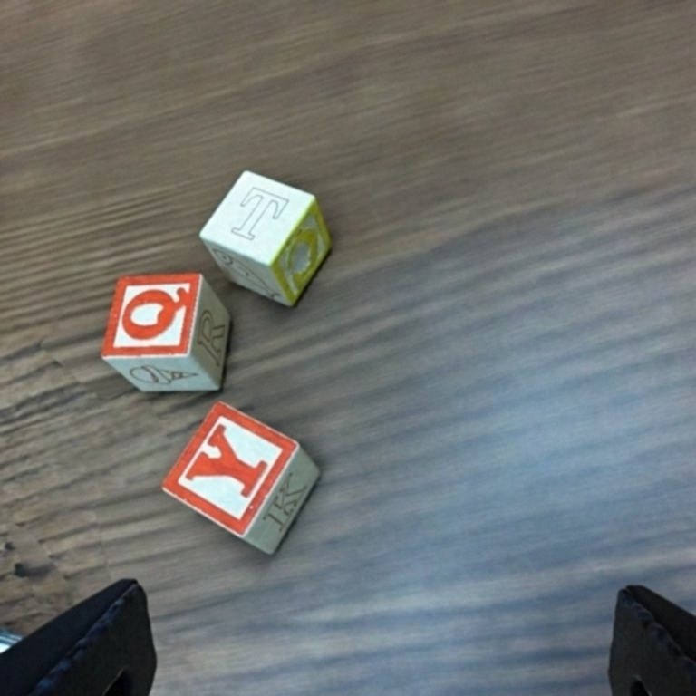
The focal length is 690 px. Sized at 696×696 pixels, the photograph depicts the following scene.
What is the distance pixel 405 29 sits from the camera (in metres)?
0.299

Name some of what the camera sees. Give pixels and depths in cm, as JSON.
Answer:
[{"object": "alphabet block", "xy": [182, 321], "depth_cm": 21.7}]

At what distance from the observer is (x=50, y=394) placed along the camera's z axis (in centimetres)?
25.1

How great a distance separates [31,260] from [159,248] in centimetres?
5.6

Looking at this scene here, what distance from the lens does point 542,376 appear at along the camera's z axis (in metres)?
0.220

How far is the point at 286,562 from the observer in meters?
0.210

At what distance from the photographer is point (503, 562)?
19.8 cm

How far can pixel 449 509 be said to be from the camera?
0.207 meters

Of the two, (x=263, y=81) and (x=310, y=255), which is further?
(x=263, y=81)

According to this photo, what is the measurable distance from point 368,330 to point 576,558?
9.8 centimetres

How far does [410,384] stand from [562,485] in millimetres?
57

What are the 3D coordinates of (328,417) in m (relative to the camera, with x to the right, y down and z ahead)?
(-0.006, 0.023, 0.228)

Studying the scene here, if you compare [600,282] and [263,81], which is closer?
[600,282]

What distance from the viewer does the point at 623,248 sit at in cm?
23.5

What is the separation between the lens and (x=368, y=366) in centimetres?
23.3

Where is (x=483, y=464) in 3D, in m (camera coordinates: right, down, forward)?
(0.042, 0.036, 0.212)

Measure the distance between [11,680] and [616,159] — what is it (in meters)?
0.247

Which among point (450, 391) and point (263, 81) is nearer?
point (450, 391)
